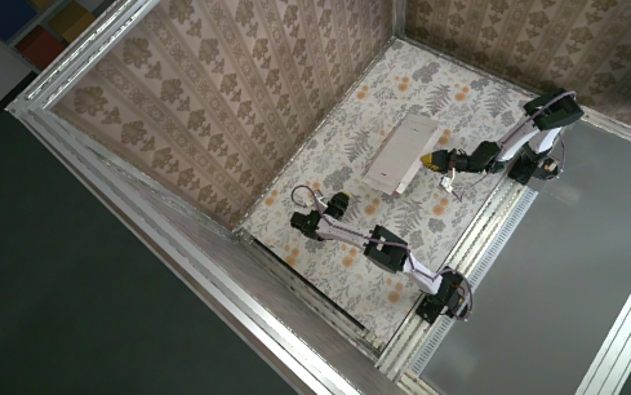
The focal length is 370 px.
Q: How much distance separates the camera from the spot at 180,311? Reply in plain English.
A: Approximately 7.3 feet.
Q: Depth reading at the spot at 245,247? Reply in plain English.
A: The spot at 245,247 sits about 5.0 feet away.
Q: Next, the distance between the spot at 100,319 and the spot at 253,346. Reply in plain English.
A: I get 7.6 feet.
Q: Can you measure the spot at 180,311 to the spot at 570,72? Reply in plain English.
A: Somewhere around 7.4 feet.
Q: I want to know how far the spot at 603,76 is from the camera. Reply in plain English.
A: Close to 4.2 feet.
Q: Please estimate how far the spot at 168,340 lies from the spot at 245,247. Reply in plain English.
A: My estimate is 3.6 feet.
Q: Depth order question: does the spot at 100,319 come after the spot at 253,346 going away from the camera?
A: yes
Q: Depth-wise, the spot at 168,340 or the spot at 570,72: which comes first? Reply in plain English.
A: The spot at 570,72 is nearer the lens.
